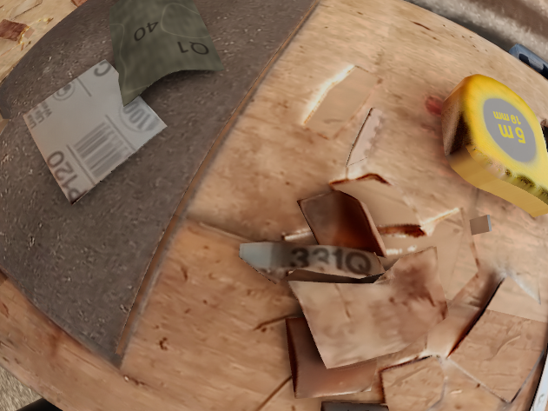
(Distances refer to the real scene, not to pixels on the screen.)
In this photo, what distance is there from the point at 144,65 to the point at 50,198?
0.096 m

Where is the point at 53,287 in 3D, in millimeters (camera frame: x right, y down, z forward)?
(-127, 45, 139)

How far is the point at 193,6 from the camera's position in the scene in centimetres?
19.0

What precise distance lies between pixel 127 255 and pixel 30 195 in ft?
0.263

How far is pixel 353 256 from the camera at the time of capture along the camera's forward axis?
0.477 ft

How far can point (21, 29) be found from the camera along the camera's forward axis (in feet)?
0.619

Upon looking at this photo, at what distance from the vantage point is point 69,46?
168 mm

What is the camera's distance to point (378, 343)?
0.452 ft

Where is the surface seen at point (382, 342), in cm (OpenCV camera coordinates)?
(5.5, 7.0, 13.8)

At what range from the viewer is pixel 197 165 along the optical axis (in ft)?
0.513

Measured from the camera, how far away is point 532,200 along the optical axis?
0.134 m

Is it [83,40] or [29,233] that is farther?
[83,40]

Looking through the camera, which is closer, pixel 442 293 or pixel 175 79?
pixel 442 293

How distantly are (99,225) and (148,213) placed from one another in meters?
0.030

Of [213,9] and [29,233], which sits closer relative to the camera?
[29,233]

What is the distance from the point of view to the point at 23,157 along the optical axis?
148 millimetres
